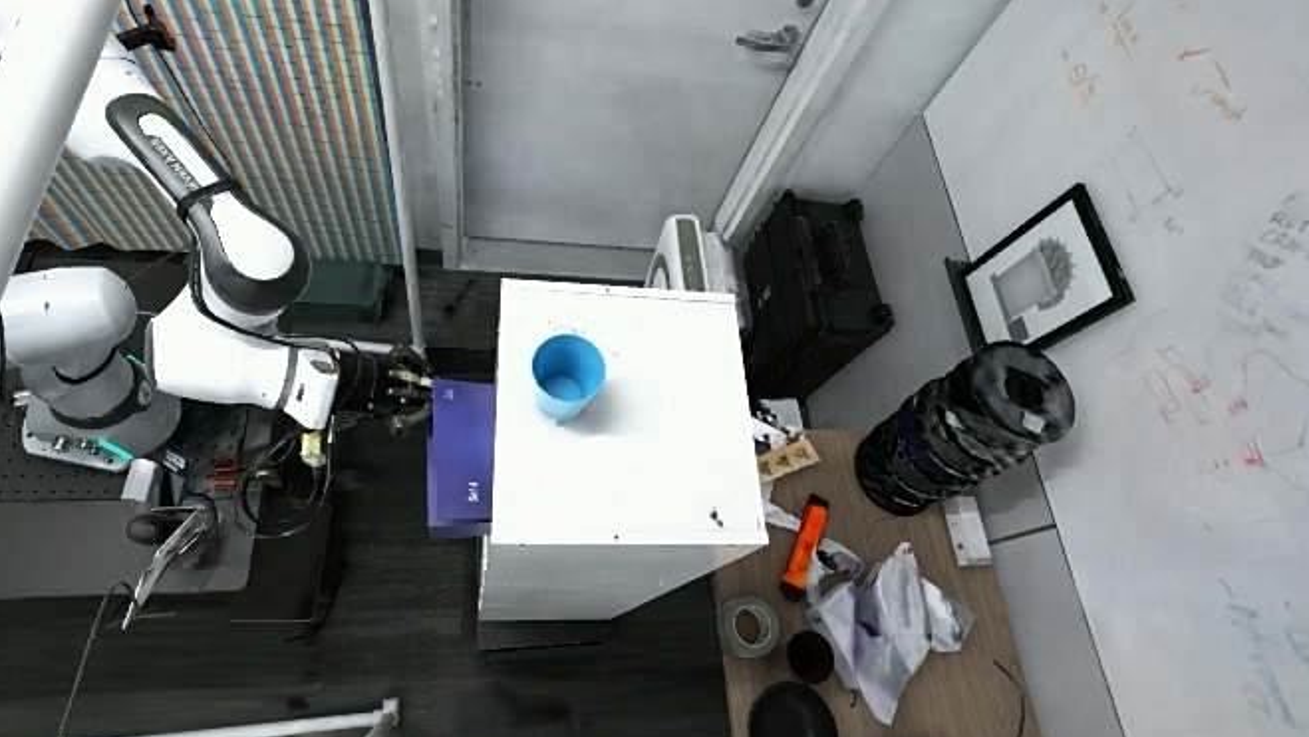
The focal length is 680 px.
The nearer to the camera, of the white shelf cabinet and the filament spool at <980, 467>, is the white shelf cabinet.
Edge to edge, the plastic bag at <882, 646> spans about 0.5 feet.
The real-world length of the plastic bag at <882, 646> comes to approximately 1.0 feet.
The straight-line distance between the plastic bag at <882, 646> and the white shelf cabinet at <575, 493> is 3.0 feet.
